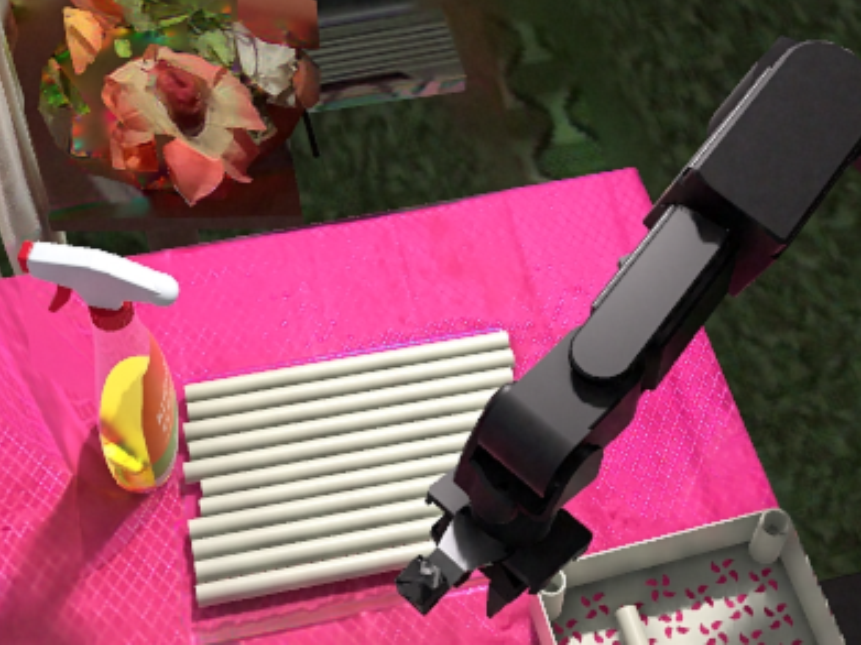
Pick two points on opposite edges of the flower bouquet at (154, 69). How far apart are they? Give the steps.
True size ≈ 26.1 cm
Edge pixels: (62, 40), (299, 116)
Size in pixels = √((299 − 62)² + (116 − 40)²) = 249 px
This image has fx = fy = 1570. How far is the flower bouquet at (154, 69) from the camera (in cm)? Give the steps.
Depth = focal length × true size / size in pixels = 1570 × 26.1 / 249 = 164.6 cm
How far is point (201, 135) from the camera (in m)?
1.56
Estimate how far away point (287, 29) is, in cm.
168.4
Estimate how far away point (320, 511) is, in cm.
127.8
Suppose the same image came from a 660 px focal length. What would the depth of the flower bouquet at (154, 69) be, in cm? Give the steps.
Depth = focal length × true size / size in pixels = 660 × 26.1 / 249 = 69.2 cm
